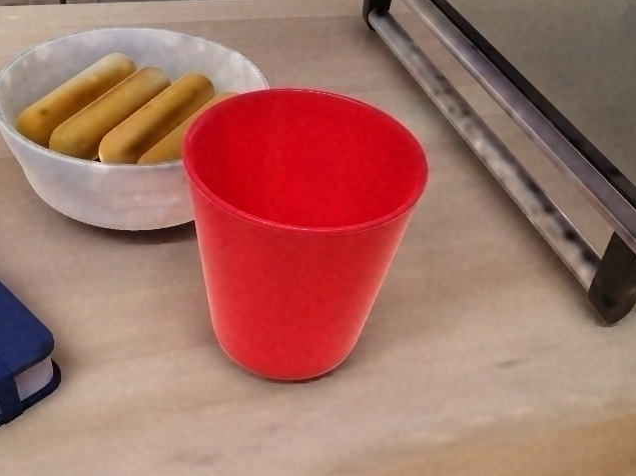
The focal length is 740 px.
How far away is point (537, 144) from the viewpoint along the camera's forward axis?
318mm

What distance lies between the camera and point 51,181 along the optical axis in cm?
28.3

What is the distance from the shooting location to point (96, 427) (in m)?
0.24

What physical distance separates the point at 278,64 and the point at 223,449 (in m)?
0.26

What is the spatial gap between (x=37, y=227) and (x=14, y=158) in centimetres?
5.2

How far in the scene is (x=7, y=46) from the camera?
42.4cm

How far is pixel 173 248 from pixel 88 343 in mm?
59

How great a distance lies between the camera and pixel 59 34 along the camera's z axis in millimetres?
441

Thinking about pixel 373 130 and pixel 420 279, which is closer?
pixel 373 130

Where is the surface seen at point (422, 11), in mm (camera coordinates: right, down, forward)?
(56, -123, 402)

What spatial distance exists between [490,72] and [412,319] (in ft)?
0.44

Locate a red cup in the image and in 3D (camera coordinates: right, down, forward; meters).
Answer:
(285, 284), at (-0.010, 0.014, 0.221)

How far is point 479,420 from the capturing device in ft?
0.86

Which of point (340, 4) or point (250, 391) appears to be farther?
point (340, 4)

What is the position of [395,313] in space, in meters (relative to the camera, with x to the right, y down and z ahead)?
(0.031, 0.030, 0.298)

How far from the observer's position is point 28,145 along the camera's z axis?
10.74 inches

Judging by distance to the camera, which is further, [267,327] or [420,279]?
[420,279]

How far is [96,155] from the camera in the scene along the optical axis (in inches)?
11.91
